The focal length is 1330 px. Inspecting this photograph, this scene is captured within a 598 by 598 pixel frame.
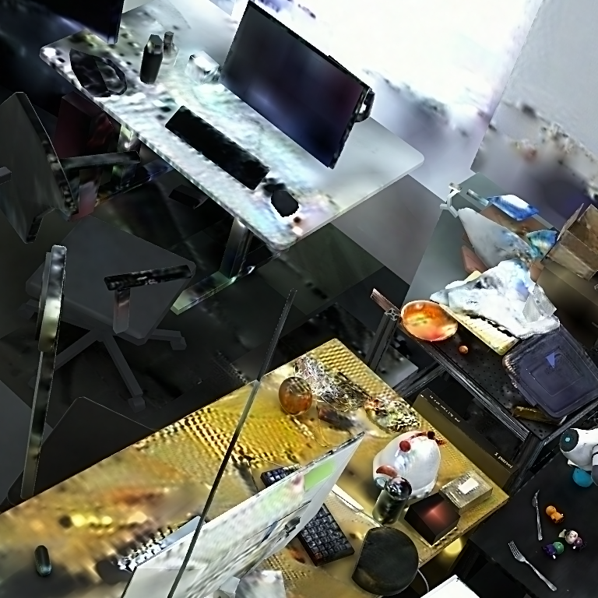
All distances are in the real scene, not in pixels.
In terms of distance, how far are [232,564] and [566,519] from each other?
123.6 cm

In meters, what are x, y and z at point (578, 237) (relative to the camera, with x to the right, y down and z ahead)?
(0.951, -0.208, 4.536)

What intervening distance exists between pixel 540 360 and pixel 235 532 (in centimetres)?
151.1

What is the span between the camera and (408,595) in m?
4.581

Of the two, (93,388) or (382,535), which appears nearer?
(382,535)

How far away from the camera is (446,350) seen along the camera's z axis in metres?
4.292

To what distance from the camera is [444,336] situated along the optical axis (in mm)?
4281

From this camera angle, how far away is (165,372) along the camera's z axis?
501.7 cm

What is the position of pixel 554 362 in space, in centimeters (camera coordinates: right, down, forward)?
(82.5, 20.5, 429.3)

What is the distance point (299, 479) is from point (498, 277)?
1349 mm

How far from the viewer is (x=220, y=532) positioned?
3.082 m

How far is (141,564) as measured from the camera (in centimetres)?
292.5

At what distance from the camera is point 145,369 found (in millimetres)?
5002

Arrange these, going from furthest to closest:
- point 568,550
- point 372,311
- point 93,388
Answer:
point 372,311, point 93,388, point 568,550

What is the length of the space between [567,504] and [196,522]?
3.867 ft

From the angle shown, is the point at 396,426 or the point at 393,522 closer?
the point at 393,522

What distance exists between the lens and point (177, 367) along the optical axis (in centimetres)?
505.0
